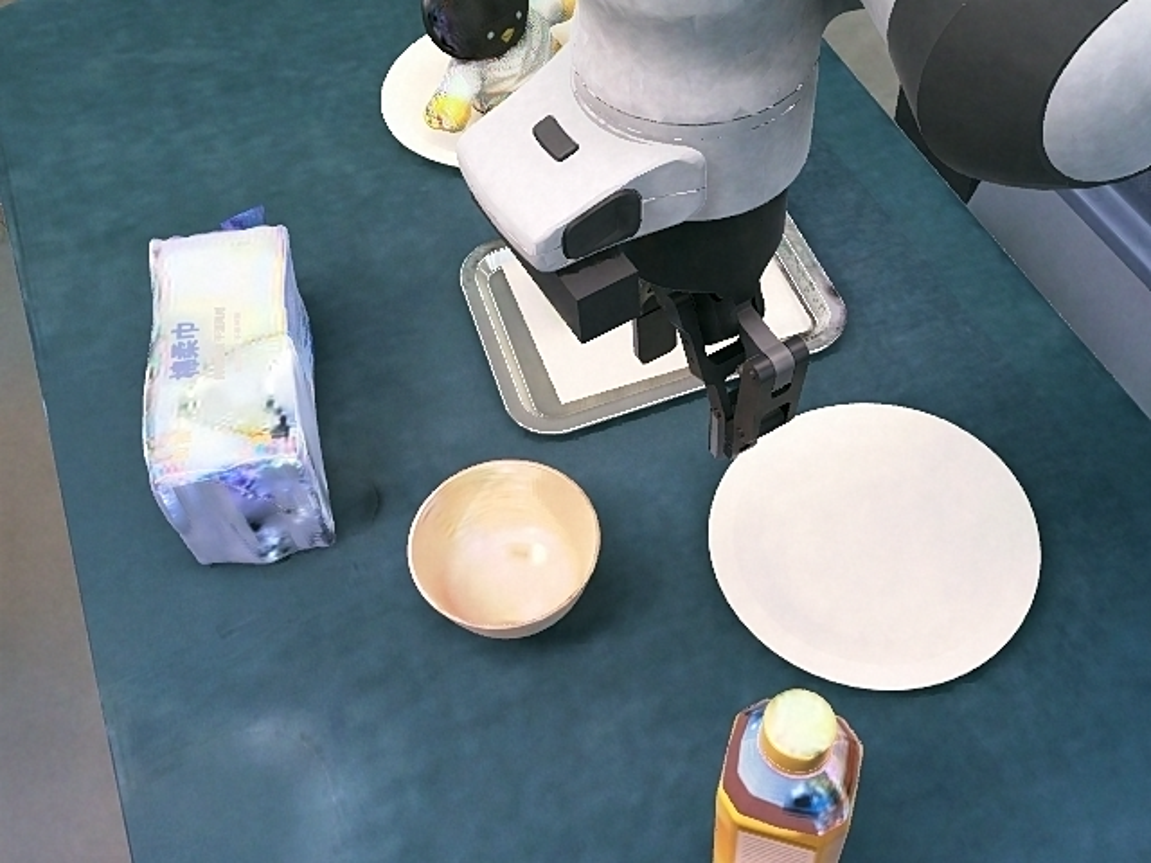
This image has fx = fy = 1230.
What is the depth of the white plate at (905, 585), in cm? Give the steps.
Physical size ≈ 20.7 cm
Opposite edges: (726, 471), (1023, 619)
Apparent size = √((1023 - 726)² + (619 - 471)²) = 332 px
Depth = focal length · physical size / apparent size = 1230 · 20.7 / 332 = 76.7 cm
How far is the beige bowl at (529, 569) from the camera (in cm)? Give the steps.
Physical size ≈ 11.5 cm
Opposite edges: (422, 505), (584, 586)
Apparent size = √((584 - 422)² + (586 - 505)²) = 181 px
Depth = focal length · physical size / apparent size = 1230 · 11.5 / 181 = 78.1 cm
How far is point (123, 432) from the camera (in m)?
0.908
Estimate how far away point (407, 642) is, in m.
0.793
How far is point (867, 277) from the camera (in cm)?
93.5
